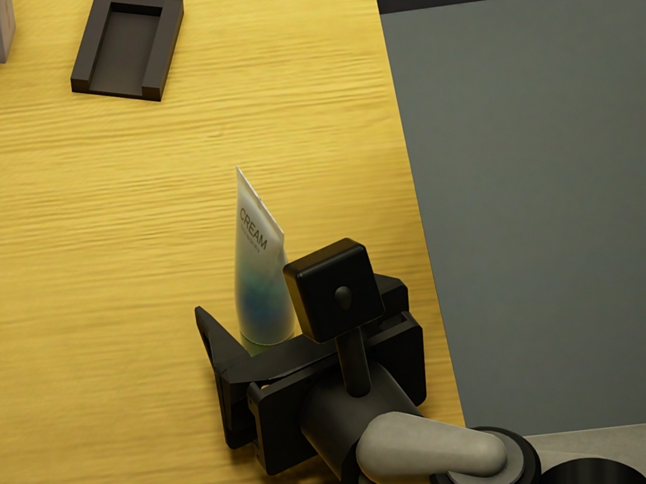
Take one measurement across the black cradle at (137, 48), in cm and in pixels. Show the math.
Physical size ~ 5.9 cm
Edge pixels: (83, 34), (172, 57)
Apparent size = sqrt((172 - 83)**2 + (57 - 34)**2) = 92 px
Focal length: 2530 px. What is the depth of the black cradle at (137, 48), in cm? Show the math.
Depth = focal length * physical size / apparent size = 2530 * 5.9 / 92 = 162.2 cm
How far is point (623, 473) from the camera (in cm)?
128.7
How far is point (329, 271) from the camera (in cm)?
129.7
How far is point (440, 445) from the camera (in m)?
1.297
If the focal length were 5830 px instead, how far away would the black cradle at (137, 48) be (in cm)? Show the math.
Depth = focal length * physical size / apparent size = 5830 * 5.9 / 92 = 373.9 cm
